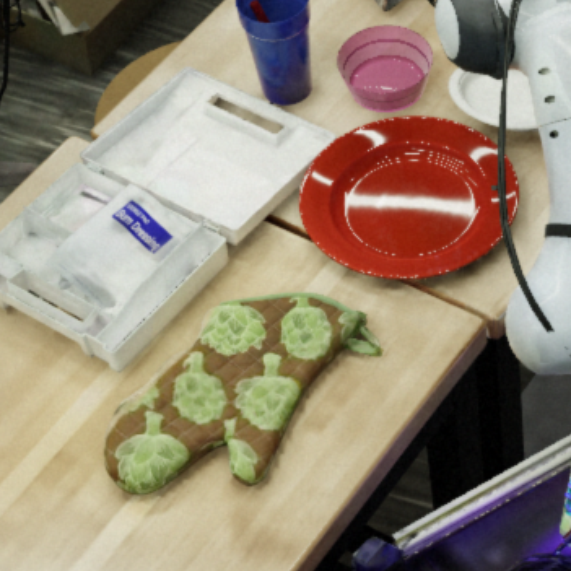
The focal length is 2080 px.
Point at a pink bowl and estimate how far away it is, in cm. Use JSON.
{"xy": [368, 75], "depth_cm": 261.7}
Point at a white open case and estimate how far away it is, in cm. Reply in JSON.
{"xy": [176, 160], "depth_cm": 252.3}
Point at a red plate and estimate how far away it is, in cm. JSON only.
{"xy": [383, 204], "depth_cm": 248.4}
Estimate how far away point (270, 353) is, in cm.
232.3
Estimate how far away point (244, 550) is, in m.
2.193
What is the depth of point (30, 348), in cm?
235.7
